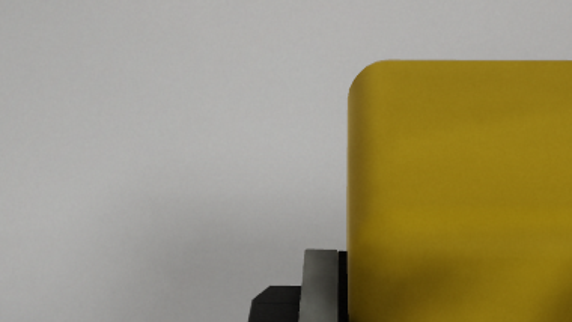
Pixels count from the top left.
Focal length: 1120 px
Is it the spot at pixel 310,279 or the spot at pixel 82,315 that's farther from the camera? The spot at pixel 82,315 is the more distant one.
Estimate how far from the lens the spot at pixel 82,167 is. Approximately 280 mm.
Which is farther out, the spot at pixel 292,283 or the spot at pixel 559,154? The spot at pixel 292,283 sits farther back.
How far is it from the spot at pixel 292,283 over to the spot at pixel 82,167? approx 62 mm
Q: distance between the spot at pixel 328,283 and the spot at pixel 559,154? My estimate is 34 mm.
